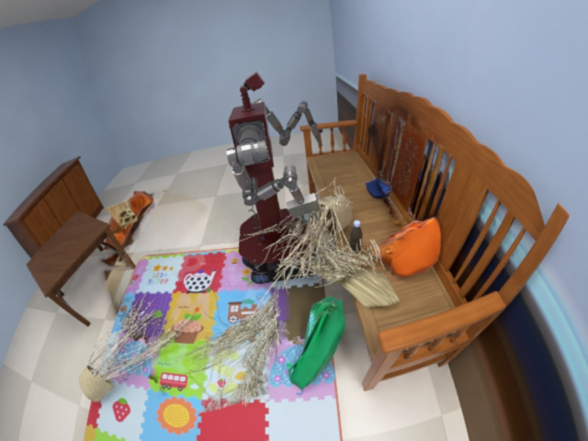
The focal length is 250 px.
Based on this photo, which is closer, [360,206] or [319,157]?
[360,206]

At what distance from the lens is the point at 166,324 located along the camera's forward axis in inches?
62.65

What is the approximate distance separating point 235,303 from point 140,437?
1.182m

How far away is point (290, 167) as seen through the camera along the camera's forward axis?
1.097 meters

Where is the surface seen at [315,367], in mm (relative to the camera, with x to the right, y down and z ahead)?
(112, 760, 1167)

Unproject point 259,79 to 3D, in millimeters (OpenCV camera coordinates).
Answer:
(-161, -659, 1057)

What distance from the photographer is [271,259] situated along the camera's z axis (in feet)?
5.111

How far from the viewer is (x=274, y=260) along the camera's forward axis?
1550 millimetres

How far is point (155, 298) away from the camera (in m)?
1.752

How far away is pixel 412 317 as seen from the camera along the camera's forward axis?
1038 millimetres

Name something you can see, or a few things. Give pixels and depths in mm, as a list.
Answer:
- green bag (304, 368): 1187 mm
- blue cloth bag (382, 192): 1699 mm
- orange bag (409, 250): 1144 mm

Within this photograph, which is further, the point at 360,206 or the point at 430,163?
the point at 360,206

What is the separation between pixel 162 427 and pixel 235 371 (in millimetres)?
621

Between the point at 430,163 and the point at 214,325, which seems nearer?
the point at 430,163

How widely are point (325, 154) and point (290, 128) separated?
30.63 inches

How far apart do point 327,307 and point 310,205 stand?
20.58 inches

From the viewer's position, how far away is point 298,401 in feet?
3.782

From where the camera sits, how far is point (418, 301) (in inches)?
43.07
